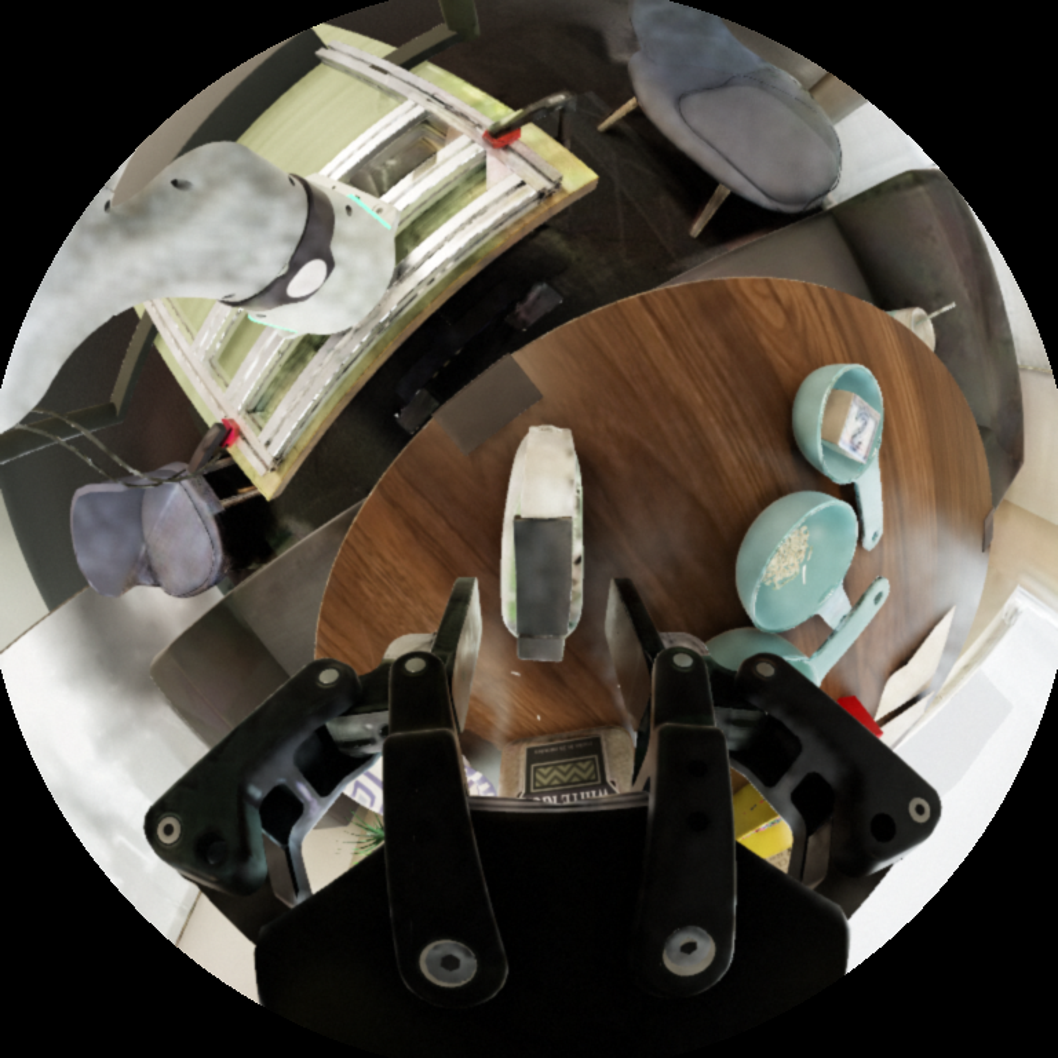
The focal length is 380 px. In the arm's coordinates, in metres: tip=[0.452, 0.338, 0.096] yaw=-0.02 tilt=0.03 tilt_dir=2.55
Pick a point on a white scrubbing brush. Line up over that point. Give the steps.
White scrubbing brush: at (554, 547)
Where the gripper would land: (542, 578)
Gap right in the picture ~ 0.004 m
Gap up in the picture ~ 0.012 m
Picture right, in the arm's axes = (cos(yaw), sin(yaw)) = (cos(-0.02), sin(-0.02)) = (1.000, -0.020)
Picture up, in the arm's axes = (-sin(yaw), cos(yaw)) = (0.020, 1.000)
Move = gap right * picture right + gap up * picture up = 0.004 * (1.000, -0.020) + 0.012 * (0.020, 1.000) = (0.004, 0.012) m
New position = tip + move = (0.452, 0.338) + (0.004, 0.012) = (0.456, 0.350) m
Distance to move = sqrt(0.004**2 + 0.012**2) = 0.013 m
Lined up already (within 0.02 m)? 0.013 < 0.02, so yes
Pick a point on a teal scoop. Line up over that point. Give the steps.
Teal scoop: at (791, 544)
Where the gripper would land: (542, 578)
Gap right in the picture ~ 0.149 m
Gap up in the picture ~ -0.011 m (as if seen from straight overhead; perspective puts the point's pixel above the landing spot)
Picture right, in the arm's axes = (cos(yaw), sin(yaw)) = (cos(-0.02), sin(-0.02)) = (1.000, -0.020)
Picture up, in the arm's axes = (-sin(yaw), cos(yaw)) = (0.020, 1.000)
Move = gap right * picture right + gap up * picture up = 0.149 * (1.000, -0.020) + (-0.011) * (0.020, 1.000) = (0.149, -0.014) m
New position = tip + move = (0.452, 0.338) + (0.149, -0.014) = (0.601, 0.324) m
Distance to move = sqrt(0.149**2 + (-0.014)**2) = 0.150 m
Lined up already (within 0.02 m)? 0.150 >= 0.02, so no
